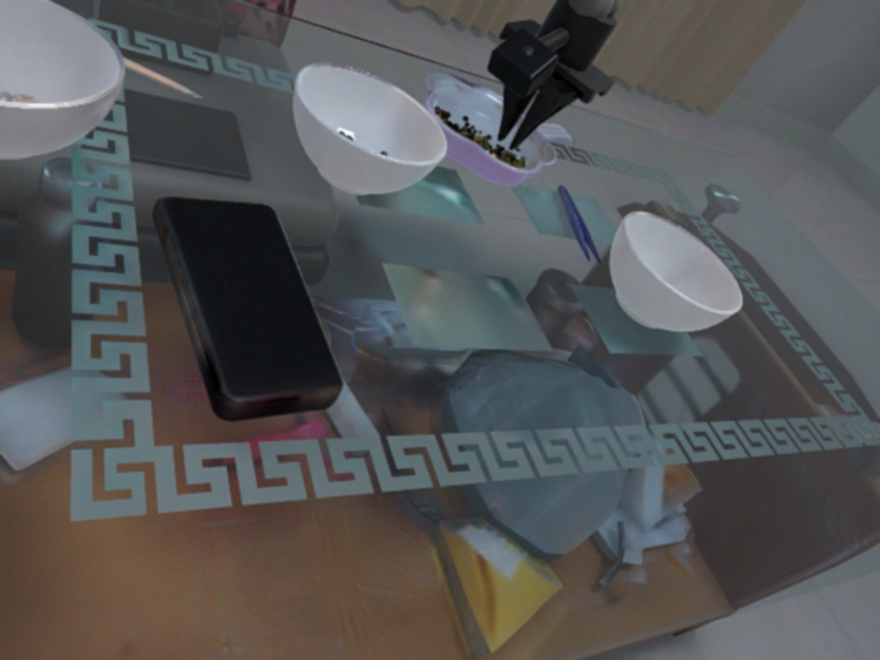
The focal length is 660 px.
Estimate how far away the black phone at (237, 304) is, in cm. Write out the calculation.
Actual size: about 7.4 cm
Opposite edges: (184, 321), (305, 283)
Apparent size = sqrt((305 - 184)^2 + (321 - 283)^2) = 127 px
Depth = focal length * actual size / apparent size = 660 * 7.4 / 127 = 38.5 cm
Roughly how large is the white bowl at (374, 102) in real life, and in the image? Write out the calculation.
Actual size: about 11.7 cm
Opposite edges: (301, 69), (414, 182)
Apparent size = sqrt((414 - 301)^2 + (182 - 69)^2) = 160 px
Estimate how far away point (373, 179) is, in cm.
46.7
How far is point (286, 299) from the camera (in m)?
0.380
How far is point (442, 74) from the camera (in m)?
0.663
